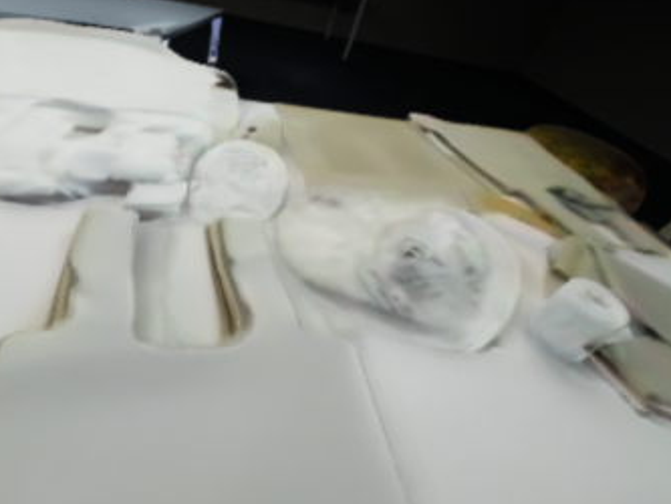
Of the surface at (105, 148) and the surface at (133, 230), is the latter farther from the camera? Nope.
How big is the depth gap between the surface at (138, 5) and the surface at (379, 323)? 927 millimeters.
how far is it the surface at (138, 5) to the surface at (516, 162) 1746 millimeters.
what is distance of the surface at (125, 299) to the camera 467 millimeters.
Measured from the camera, is the surface at (127, 446) farther than the surface at (516, 162)? Nope.
How far is the surface at (125, 299) to the surface at (105, 148)? 358 millimeters.
